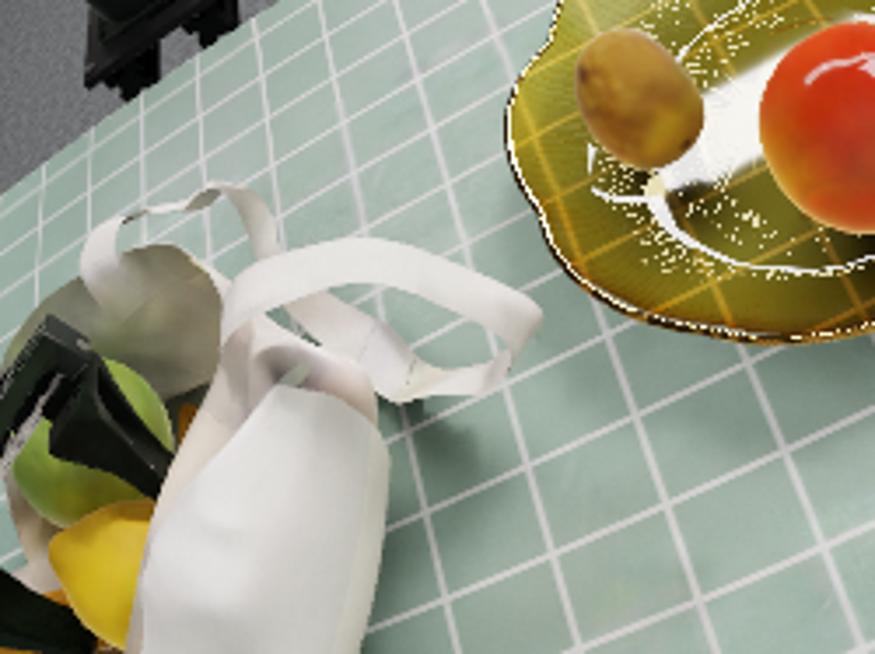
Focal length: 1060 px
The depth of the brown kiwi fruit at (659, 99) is 15.7 inches.
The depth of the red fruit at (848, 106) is 12.7 inches.
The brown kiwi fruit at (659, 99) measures 2.4 inches across.
